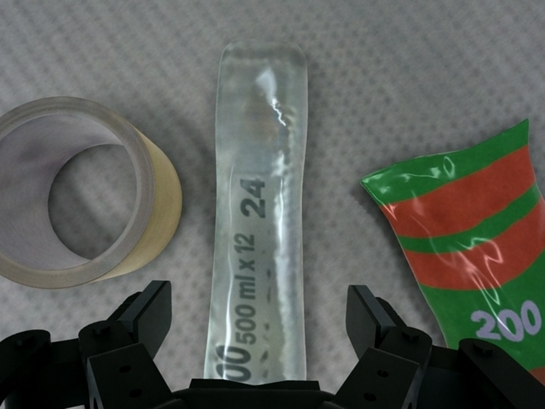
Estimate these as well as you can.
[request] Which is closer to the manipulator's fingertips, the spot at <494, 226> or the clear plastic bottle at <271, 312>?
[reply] clear plastic bottle at <271, 312>
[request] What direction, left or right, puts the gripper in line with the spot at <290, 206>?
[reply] right
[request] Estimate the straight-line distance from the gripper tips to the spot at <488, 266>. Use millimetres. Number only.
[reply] 120
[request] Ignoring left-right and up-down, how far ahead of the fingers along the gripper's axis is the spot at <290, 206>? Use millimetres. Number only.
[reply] 23
